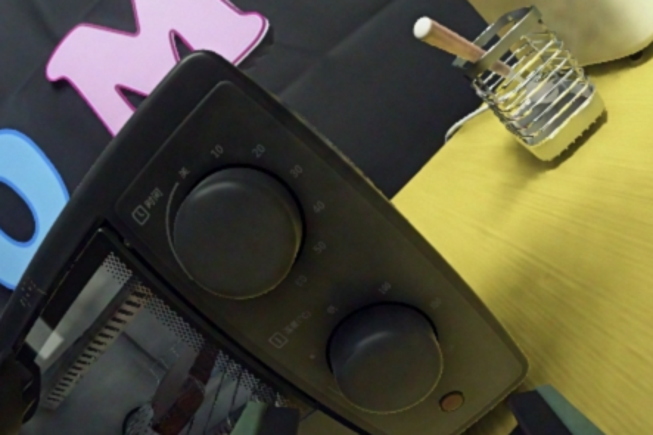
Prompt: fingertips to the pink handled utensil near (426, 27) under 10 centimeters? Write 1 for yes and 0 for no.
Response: 0

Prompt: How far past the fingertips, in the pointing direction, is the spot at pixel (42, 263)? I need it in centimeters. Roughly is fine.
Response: 3 centimeters.

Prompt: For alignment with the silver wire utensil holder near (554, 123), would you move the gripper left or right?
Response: Right!

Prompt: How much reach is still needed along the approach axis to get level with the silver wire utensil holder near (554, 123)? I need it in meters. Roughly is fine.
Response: Roughly 0.22 meters ahead of the tips.

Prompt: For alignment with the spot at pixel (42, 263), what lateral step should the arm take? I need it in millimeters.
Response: Around 127 millimeters to the left.

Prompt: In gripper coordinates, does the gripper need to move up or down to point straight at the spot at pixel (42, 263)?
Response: You'd move up.

